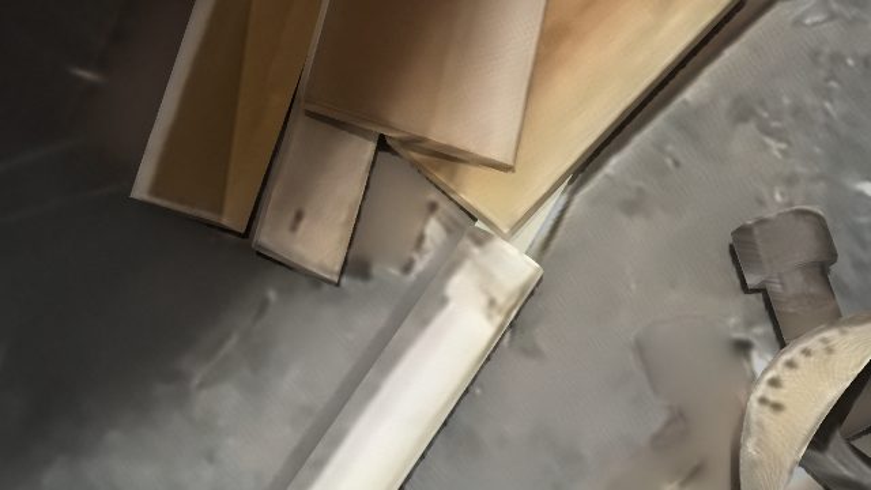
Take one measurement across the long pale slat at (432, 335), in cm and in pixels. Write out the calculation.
Actual size ≈ 3.0 cm
Opposite edges: (406, 317), (478, 367)
Size in pixels = √((478 - 406)² + (367 - 317)²) = 88 px
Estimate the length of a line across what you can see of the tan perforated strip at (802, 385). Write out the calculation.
Actual size ≈ 6.5 cm
Opposite edges: (740, 484), (847, 315)
Size in pixels = √((847 - 740)² + (484 - 315)²) = 200 px
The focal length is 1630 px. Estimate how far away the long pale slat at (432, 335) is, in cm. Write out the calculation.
Distance = focal length × actual size / size in pixels = 1630 × 3.0 / 88 = 55.6 cm
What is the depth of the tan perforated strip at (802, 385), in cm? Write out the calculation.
Distance = focal length × actual size / size in pixels = 1630 × 6.5 / 200 = 53.0 cm
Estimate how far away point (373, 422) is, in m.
0.541
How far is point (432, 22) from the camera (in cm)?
57.8
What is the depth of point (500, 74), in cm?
57.8
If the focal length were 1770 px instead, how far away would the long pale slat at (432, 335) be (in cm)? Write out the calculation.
Distance = focal length × actual size / size in pixels = 1770 × 3.0 / 88 = 60.3 cm
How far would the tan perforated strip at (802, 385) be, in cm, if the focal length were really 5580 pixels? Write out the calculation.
Distance = focal length × actual size / size in pixels = 5580 × 6.5 / 200 = 181.3 cm
